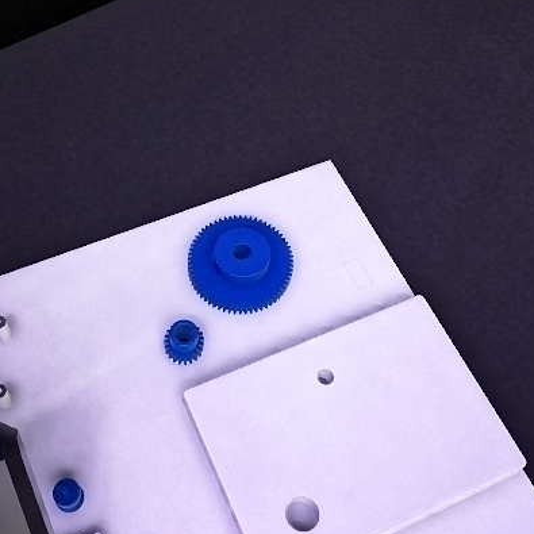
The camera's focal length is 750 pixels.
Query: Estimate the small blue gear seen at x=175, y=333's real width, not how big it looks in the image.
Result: ~2.2 cm
